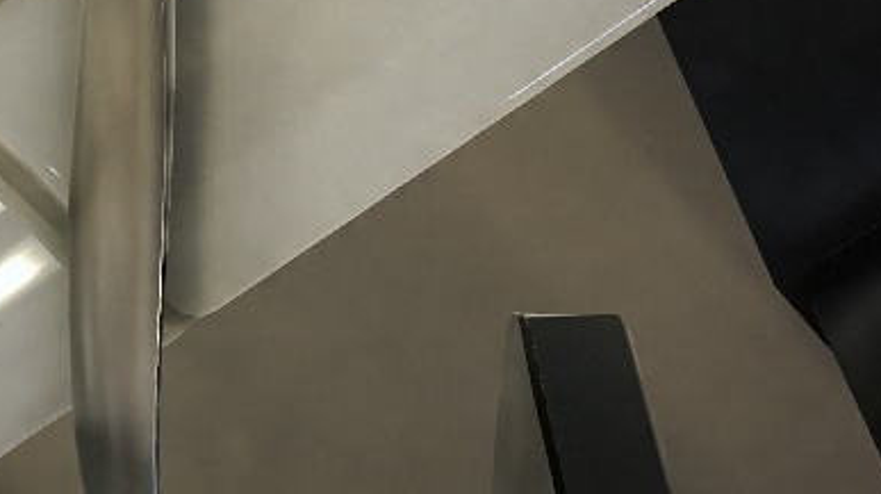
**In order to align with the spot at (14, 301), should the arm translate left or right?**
Easy: left.

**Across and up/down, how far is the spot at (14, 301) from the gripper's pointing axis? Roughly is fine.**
It's 0.02 m to the left and 0.03 m down in the gripper's frame.

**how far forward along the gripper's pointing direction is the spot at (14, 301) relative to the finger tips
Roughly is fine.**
Something like 0.05 m.

